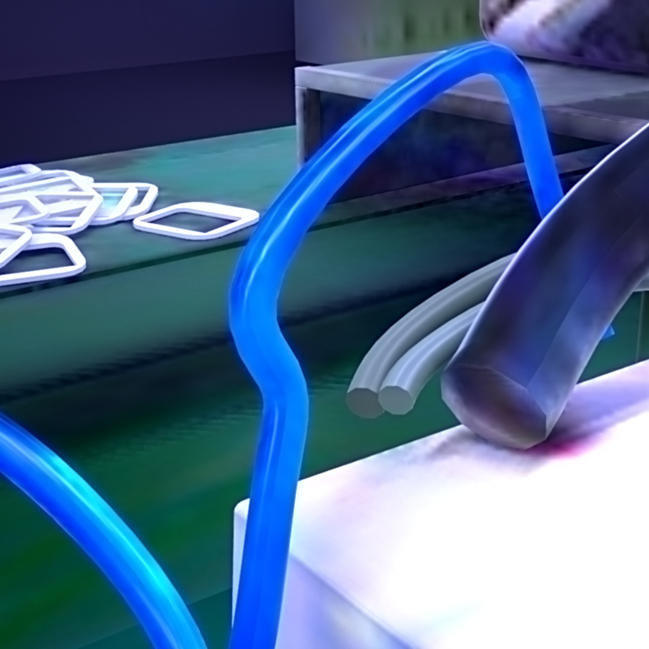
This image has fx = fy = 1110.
Depth to the blue hose at pixel (273, 524), please. [centimetres] Digits only.
Answer:
19.2
is the point at (103, 274) behind the thick dark hose at pixel (488, 393) depth-wise
Answer:
yes
Please tell me the depth of the point at (282, 152) as seen from the camera. [centimetres] Digits only.
Answer:
119.6
Guess how far the point at (378, 391) is from the lens. [centimetres] Digits only.
Answer:
29.8
